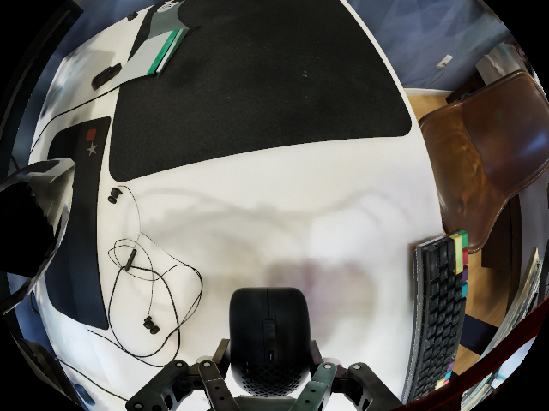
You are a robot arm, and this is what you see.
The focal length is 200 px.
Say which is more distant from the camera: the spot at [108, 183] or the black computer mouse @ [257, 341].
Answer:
The spot at [108, 183] is the farther one.
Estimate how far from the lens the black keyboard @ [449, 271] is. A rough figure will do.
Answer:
The depth is 17 centimetres.
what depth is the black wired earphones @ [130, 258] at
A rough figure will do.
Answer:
18 centimetres.
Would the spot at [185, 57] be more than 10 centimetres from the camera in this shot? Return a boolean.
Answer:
true
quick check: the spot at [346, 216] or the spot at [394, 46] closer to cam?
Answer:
The spot at [346, 216].
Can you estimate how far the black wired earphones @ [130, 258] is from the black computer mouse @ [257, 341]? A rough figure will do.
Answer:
Around 17 centimetres.
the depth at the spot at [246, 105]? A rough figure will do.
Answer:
Its depth is about 21 centimetres.
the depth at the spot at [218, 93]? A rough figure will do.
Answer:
Maybe 21 centimetres.
